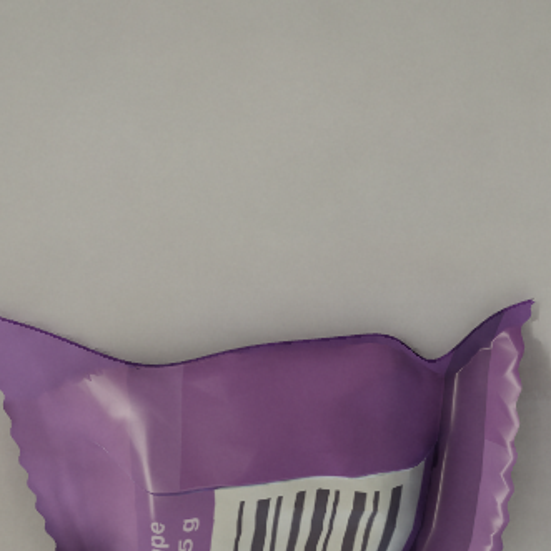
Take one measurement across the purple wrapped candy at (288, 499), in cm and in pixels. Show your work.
Actual size ≈ 6.0 cm
Endpoints: (35, 505), (512, 494)
Size in the image = √((512 - 35)² + (505 - 494)²) = 477 px
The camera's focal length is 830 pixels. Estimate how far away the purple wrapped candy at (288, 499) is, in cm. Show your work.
Depth = focal length · actual size / size in the image = 830 · 6.0 / 477 = 10.4 cm
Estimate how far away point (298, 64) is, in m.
0.082
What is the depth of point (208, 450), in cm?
9.8
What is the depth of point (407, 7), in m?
0.079
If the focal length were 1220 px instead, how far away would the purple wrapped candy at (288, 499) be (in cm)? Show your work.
Depth = focal length · actual size / size in the image = 1220 · 6.0 / 477 = 15.3 cm
